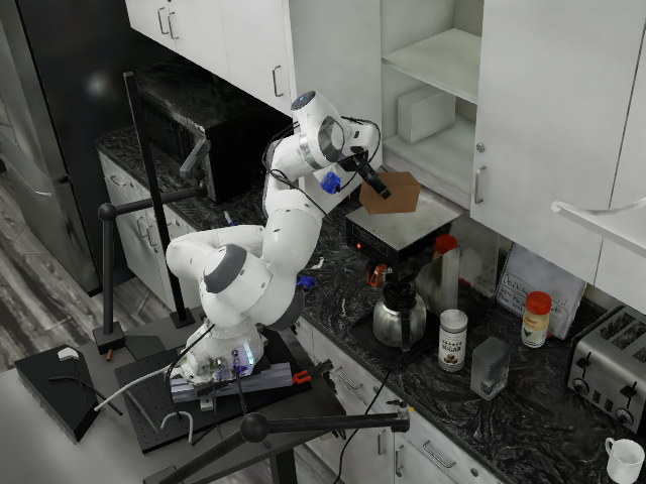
How far away does the door at 203,48 sit from the point where this was shot? Roughly is fine.
Answer:
Depth: 10 ft.
Tell me how far into the scene point 380,464 sits, measured from the camera. Roughly is fine.
Answer:
Depth: 8 ft.
Looking at this photo, what's the depth of point 132,69? Roughly is fine.
Answer:
Depth: 12 ft.
Find the depth of point 364,342. Roughly is fine.
Answer:
8 ft.
How far apart are the door at 203,48 and point 329,435 in real space, point to point? Roughly is fine.
Answer:
It comes to 5 ft.
